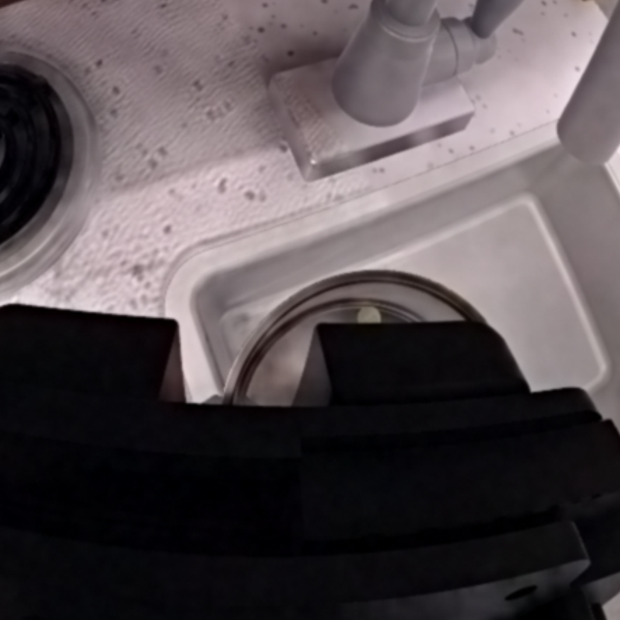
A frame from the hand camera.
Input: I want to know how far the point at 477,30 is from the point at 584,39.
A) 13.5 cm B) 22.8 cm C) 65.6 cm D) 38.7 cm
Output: A) 13.5 cm
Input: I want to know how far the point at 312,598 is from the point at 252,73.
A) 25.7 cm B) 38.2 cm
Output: A) 25.7 cm
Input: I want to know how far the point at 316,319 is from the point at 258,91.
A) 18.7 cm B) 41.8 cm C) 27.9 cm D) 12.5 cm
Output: D) 12.5 cm
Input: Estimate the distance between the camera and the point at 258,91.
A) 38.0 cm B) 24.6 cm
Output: B) 24.6 cm
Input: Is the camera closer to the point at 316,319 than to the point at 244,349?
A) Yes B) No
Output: B) No
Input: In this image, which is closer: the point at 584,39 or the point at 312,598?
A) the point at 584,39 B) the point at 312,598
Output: B) the point at 312,598
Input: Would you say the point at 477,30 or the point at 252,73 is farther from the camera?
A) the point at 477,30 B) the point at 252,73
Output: B) the point at 252,73
